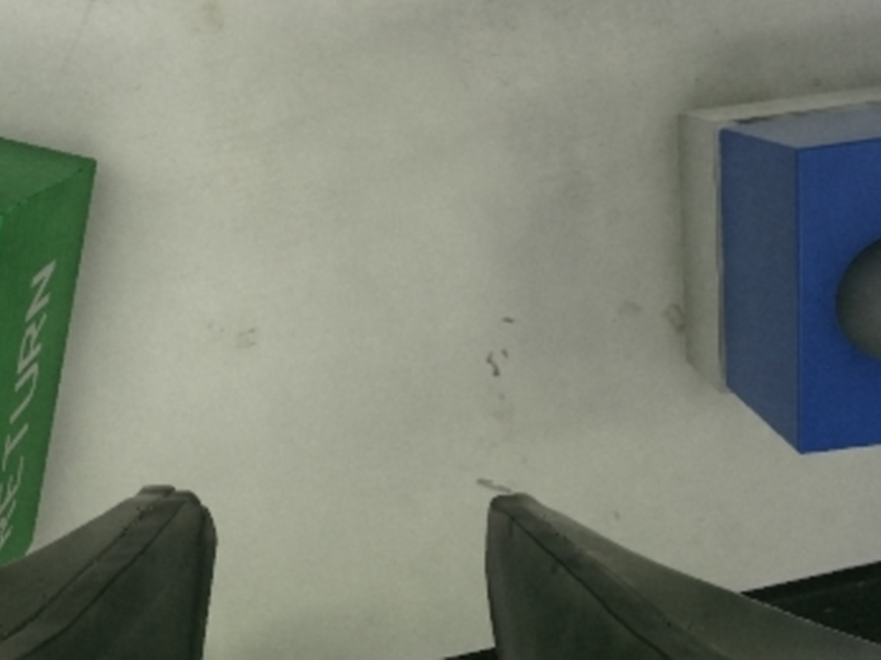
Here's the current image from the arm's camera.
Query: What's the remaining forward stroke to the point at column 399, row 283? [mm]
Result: Approximately 167 millimeters.
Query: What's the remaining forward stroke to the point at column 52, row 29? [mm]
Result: Approximately 201 millimeters.
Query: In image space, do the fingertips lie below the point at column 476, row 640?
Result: No.
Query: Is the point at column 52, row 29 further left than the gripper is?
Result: Yes.
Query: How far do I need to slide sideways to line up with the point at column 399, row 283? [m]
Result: 0.021 meters to the right.
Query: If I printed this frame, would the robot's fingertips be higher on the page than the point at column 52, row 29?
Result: No.
